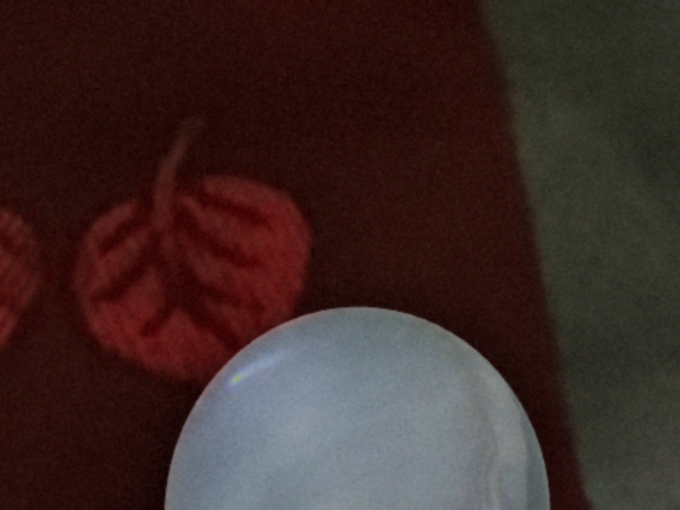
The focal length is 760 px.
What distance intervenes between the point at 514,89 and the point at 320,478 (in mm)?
110

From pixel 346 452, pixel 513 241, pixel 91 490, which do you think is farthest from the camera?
pixel 513 241

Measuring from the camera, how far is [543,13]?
182mm

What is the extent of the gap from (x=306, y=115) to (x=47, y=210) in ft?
0.193

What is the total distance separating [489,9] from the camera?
7.19 inches

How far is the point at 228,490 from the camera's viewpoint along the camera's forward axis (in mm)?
99

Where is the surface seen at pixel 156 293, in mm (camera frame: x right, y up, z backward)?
(-37, -8, -154)

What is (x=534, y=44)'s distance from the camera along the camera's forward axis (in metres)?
0.177

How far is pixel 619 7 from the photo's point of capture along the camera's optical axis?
0.179 m

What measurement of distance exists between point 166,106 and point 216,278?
0.143ft

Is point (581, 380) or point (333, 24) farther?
point (333, 24)

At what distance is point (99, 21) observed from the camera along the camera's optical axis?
0.182 meters

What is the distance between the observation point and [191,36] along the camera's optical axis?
180mm

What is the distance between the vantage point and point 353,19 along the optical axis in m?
0.181

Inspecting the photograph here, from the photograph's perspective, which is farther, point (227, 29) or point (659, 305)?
point (227, 29)

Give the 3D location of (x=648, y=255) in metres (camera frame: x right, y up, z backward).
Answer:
(0.064, 0.000, -0.156)

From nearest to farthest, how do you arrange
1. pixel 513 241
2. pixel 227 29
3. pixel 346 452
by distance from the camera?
1. pixel 346 452
2. pixel 513 241
3. pixel 227 29

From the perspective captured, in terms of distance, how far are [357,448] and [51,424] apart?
73 mm

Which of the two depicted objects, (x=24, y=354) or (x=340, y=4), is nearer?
(x=24, y=354)

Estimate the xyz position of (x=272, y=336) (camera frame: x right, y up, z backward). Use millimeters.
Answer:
(-10, -12, -116)

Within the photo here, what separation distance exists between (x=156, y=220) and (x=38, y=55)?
0.173 feet

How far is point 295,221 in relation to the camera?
16.0 centimetres

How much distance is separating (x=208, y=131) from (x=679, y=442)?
0.115 meters
